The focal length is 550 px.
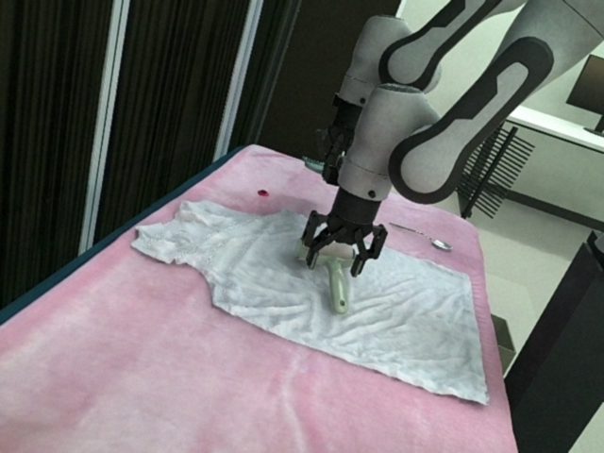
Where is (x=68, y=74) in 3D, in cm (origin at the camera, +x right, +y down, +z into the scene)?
(-48.0, -31.3, 111.9)

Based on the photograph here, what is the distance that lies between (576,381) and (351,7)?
5.212ft

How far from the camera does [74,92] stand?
3.797 ft

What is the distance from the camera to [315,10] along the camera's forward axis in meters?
2.04

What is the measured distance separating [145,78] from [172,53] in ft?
0.33

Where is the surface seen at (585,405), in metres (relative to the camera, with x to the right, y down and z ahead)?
(0.581, 0.366, 1.117)

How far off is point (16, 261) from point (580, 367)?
120.6 centimetres

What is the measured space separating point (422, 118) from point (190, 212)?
1.579 feet

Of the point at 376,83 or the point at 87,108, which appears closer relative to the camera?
the point at 376,83

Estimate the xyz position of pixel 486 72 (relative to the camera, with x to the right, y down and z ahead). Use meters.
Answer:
(0.235, -0.197, 0.695)

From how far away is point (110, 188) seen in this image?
141.8 cm

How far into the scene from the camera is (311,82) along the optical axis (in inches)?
86.81

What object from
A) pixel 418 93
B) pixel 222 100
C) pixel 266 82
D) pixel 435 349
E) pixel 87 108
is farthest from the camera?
pixel 266 82

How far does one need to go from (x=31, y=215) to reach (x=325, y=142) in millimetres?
1453

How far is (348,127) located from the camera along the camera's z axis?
3.639ft

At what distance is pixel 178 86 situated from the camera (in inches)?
57.81

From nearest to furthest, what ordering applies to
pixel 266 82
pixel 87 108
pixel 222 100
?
pixel 87 108 < pixel 222 100 < pixel 266 82

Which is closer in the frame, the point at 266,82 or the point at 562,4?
the point at 562,4

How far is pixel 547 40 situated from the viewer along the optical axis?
68.2cm

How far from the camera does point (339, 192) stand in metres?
0.90

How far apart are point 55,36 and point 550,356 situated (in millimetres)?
1159

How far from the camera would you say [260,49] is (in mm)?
1742
